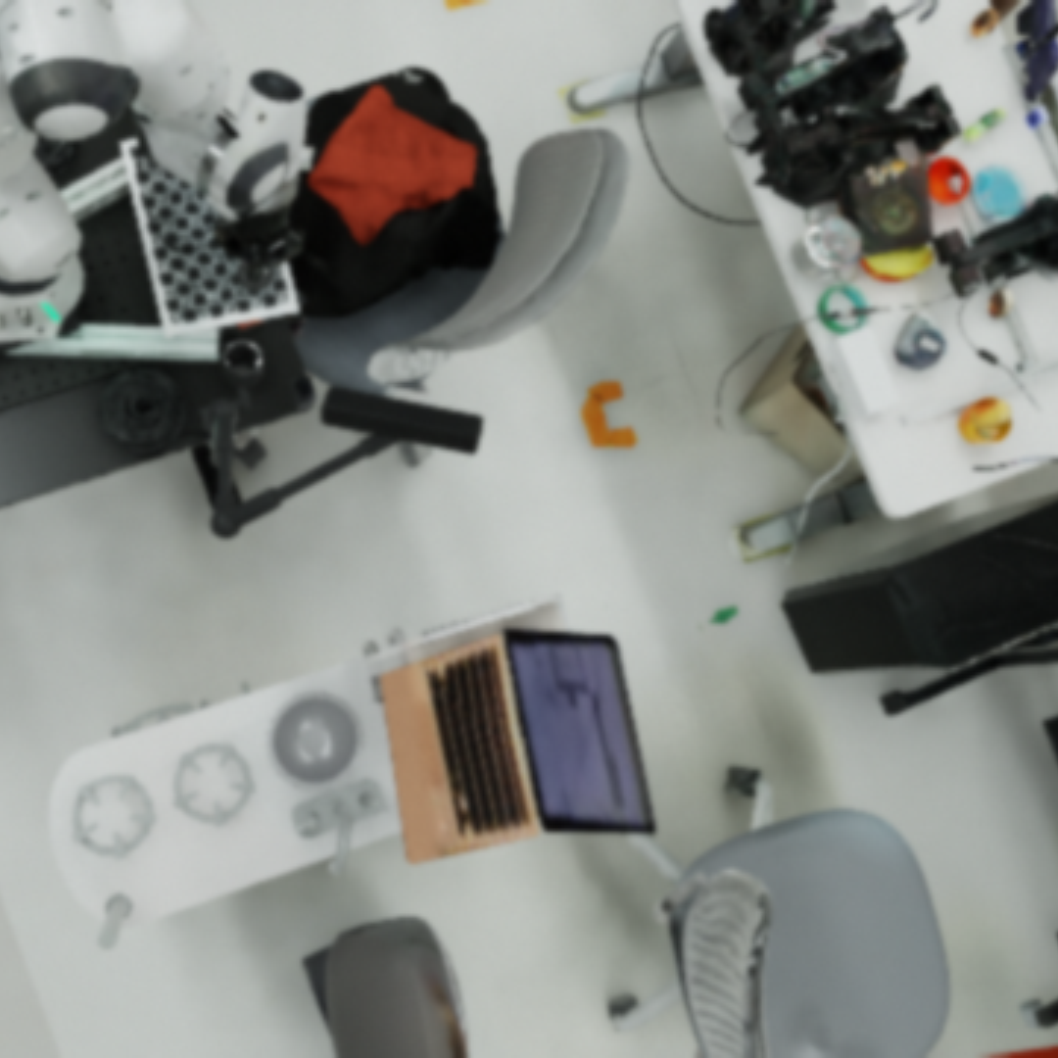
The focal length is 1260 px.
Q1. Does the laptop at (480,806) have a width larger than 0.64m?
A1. No.

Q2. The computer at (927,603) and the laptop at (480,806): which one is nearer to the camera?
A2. The laptop.

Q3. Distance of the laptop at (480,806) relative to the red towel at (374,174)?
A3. Roughly 1.00m.

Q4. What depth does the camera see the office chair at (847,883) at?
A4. Roughly 2.26m.

